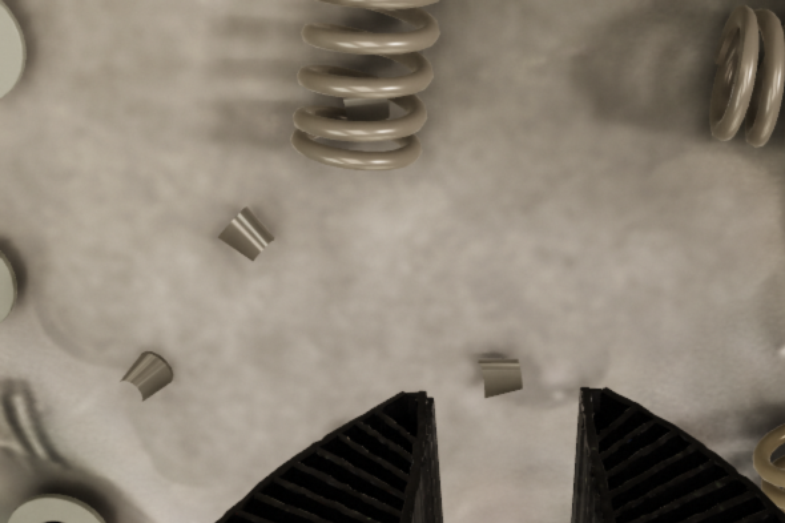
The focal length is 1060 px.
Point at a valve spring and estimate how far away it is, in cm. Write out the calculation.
Location: (327, 79)
Opposite edges: (296, 75), (425, 88)
Size in pixels = √((425 - 296)² + (88 - 75)²) = 130 px
Actual size ≈ 2.5 cm
Depth = focal length · actual size / size in pixels = 1060 · 2.5 / 130 = 20.4 cm
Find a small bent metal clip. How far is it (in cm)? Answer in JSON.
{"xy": [500, 378], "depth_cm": 24.7}
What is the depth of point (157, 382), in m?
0.247
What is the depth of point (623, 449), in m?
0.143
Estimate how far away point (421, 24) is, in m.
0.206
